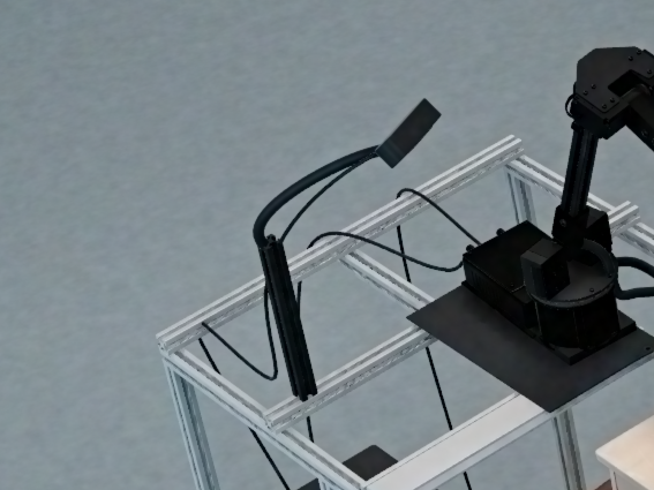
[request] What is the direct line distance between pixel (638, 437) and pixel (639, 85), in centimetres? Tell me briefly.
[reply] They're about 34 centimeters apart.
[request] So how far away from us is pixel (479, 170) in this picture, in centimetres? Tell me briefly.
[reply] 402 centimeters from the camera.
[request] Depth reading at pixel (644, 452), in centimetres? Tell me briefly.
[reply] Roughly 340 centimeters.
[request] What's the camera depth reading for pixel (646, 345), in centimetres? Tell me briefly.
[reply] That's 366 centimeters.
